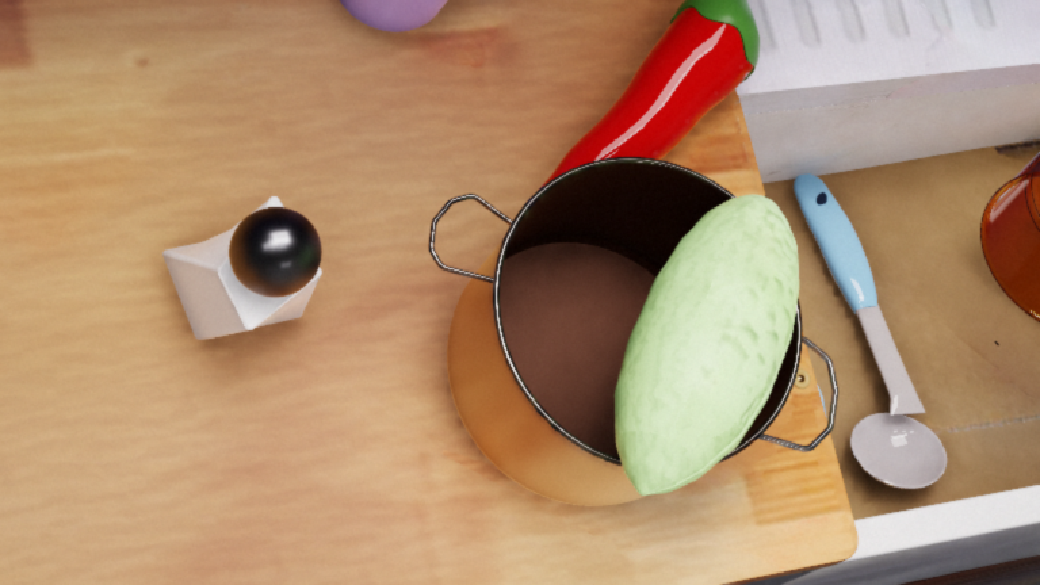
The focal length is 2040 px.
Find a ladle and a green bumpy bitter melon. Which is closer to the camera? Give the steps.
Ladle: at (920, 461), depth ≈ 79.0 cm
Green bumpy bitter melon: at (689, 375), depth ≈ 56.9 cm
Compare the depths: 56.9 < 79.0
Answer: green bumpy bitter melon
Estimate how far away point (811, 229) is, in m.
0.828
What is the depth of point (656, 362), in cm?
57.4
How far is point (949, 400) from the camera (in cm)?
80.9
